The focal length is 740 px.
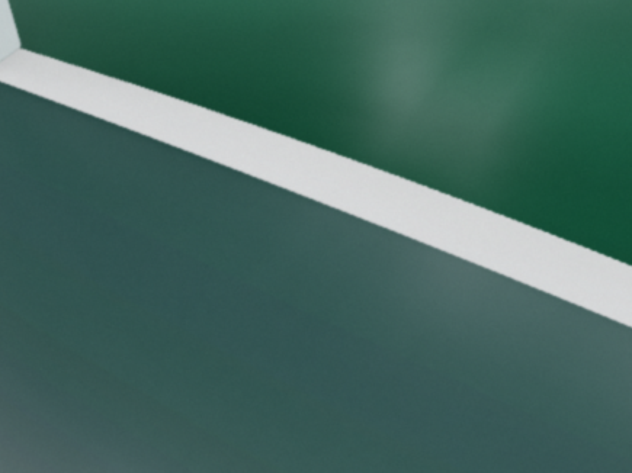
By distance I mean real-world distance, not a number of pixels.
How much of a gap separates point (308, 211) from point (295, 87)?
15.4 centimetres

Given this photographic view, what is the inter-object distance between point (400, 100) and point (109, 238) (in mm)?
234

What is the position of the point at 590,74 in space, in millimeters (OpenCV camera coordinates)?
(217, -130, 551)

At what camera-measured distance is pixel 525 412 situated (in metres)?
0.328

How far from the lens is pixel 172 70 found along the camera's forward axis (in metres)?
0.570

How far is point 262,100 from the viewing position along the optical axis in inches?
21.05

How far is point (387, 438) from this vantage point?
323 mm

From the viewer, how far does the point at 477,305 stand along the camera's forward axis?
0.373 metres

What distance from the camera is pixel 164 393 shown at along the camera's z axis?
0.343 metres

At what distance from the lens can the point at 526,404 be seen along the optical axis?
0.331 metres

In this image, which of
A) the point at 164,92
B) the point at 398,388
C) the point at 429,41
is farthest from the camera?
the point at 429,41

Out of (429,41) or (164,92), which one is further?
(429,41)

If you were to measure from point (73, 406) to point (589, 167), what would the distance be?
0.354m

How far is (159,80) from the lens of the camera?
56.1 cm

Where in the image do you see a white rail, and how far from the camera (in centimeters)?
(557,256), 39.4 centimeters

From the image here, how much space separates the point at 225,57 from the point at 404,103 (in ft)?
0.503

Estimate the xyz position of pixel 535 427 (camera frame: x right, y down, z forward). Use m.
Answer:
(0.101, 0.088, 0.322)
